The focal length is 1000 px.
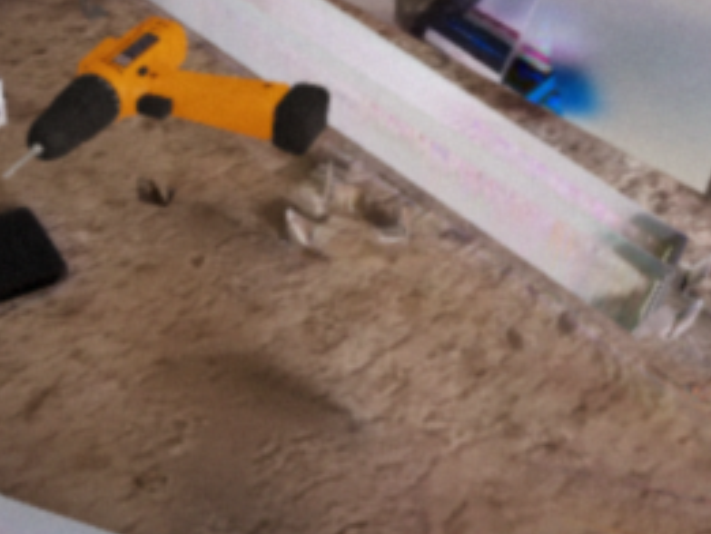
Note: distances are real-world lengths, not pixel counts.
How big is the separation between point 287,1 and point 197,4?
8.0 centimetres

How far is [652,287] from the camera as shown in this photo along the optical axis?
0.637 meters

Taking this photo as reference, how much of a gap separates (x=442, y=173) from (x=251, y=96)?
0.153 m

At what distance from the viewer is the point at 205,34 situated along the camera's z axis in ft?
2.894

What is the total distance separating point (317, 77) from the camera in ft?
2.588

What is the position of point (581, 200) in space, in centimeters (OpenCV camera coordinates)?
(14.8, -4.6, 70.0)

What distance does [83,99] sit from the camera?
0.721 metres

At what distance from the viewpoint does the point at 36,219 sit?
2.189ft

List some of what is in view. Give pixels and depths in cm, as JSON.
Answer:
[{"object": "yellow cordless drill", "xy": [246, 107], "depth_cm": 75.0}, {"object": "white profile bar", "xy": [546, 243], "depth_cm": 68.5}, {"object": "black phone", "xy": [12, 252], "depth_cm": 64.0}]

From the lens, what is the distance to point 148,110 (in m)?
0.753

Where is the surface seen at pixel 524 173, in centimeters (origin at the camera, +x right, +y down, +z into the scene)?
(11.6, -6.8, 73.2)

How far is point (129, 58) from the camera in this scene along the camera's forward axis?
76.4 cm

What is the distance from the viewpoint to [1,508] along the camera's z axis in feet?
1.500
